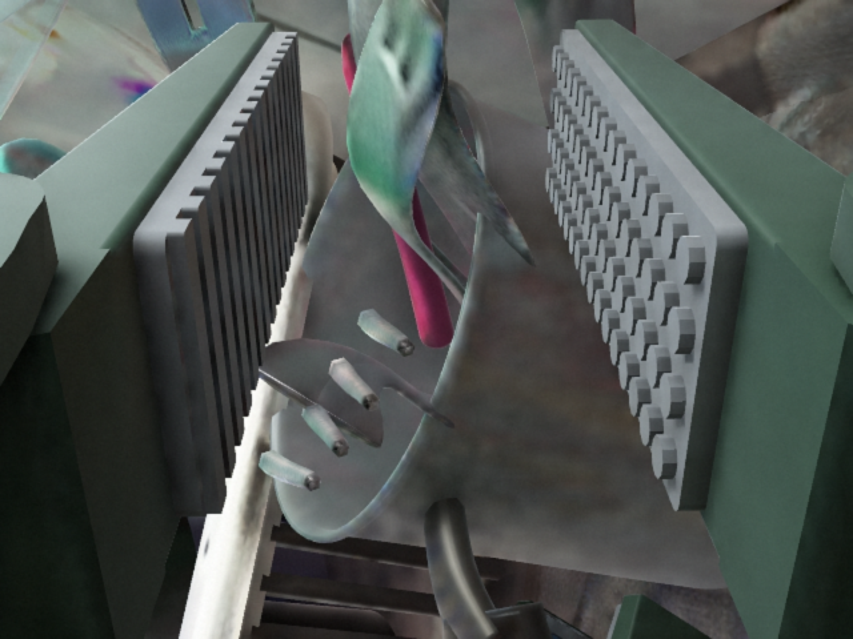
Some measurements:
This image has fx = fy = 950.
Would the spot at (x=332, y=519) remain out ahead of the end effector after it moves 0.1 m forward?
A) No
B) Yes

A

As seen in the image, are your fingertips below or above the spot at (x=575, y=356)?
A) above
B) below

A

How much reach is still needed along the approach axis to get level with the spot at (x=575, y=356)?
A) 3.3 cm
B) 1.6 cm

A

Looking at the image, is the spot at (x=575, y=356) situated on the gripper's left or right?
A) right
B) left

A

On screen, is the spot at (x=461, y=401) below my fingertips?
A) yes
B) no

A

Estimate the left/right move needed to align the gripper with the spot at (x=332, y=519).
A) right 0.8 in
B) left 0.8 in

B

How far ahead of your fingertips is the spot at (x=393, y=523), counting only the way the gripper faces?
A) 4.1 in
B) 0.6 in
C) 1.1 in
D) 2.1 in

C

